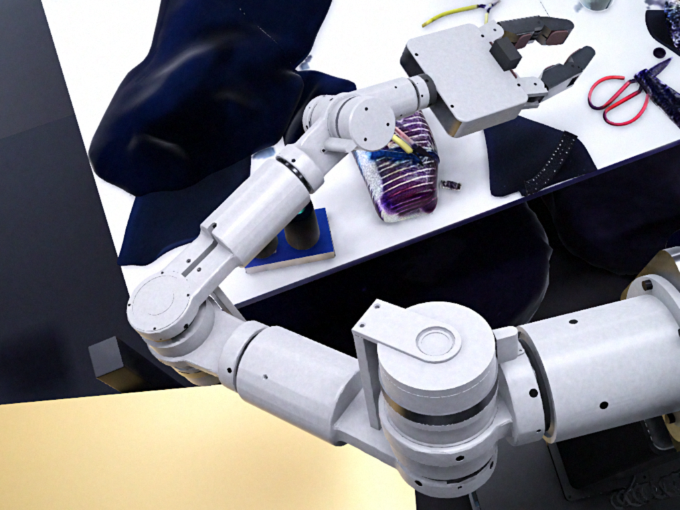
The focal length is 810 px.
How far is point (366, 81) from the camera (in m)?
1.468
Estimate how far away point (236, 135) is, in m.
1.386
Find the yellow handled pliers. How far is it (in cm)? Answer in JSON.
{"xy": [497, 2], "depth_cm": 151.2}
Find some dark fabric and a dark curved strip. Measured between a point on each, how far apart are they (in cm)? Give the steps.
Dark fabric: at (523, 165), depth ≈ 138.7 cm
Dark curved strip: at (669, 106), depth ≈ 142.2 cm
Offset in the image plane ≈ 28.3 cm
Depth offset = 142.2 - 138.7 = 3.5 cm
Straight-line distance = √(offset in the image plane² + depth offset²) = √(28.3² + 3.5²) = 28.5 cm
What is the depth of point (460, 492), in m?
0.780
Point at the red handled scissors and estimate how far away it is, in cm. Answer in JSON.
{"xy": [606, 78], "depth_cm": 144.6}
